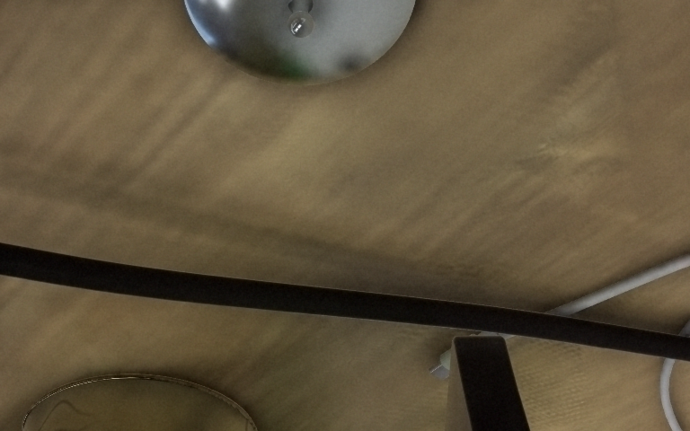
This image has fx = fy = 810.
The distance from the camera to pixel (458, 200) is 0.234 m.
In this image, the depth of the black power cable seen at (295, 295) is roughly 0.234 m.
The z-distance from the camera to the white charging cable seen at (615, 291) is 0.260 m.
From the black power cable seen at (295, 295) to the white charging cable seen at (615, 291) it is 0.104 m.
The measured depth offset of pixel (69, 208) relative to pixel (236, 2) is 0.058 m.
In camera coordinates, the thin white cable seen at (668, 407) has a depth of 0.313 m.
